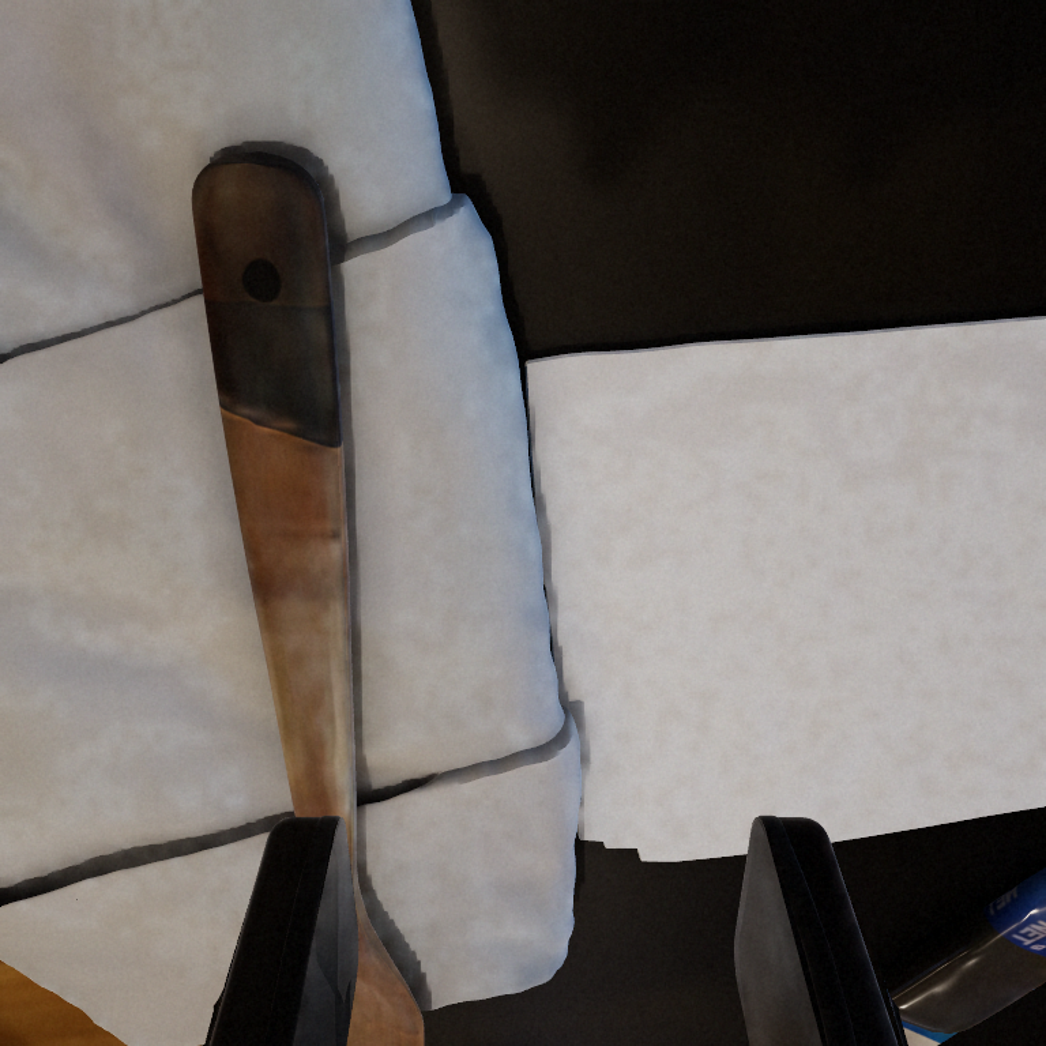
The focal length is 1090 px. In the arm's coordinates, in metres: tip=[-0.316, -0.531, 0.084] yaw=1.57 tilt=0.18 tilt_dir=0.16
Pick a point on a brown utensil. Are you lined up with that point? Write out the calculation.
Brown utensil: pixel (273, 349)
Spot straight below the gripper: (515, 278)
Gap right in the picture ≈ -0.045 m
Gap up in the picture ≈ -0.001 m
Picture right, in the arm's axes = (cos(yaw), sin(yaw)) = (cos(1.57), sin(1.57)) = (0.001, 1.000)
Picture up, in the arm's axes = (-sin(yaw), cos(yaw)) = (-1.000, 0.001)
Move = gap right × picture right + gap up × picture up = -0.045 × (0.001, 1.000) + (-0.001) × (-1.000, 0.001) = (0.001, -0.045) m
Goal = tip + move = (-0.316, -0.531) + (0.001, -0.045) = (-0.315, -0.576) m
Distance to move = √(0.001² + (-0.045)²) = 0.045 m
Lined up (within 0.02 m)? 0.045 ≥ 0.02, so no
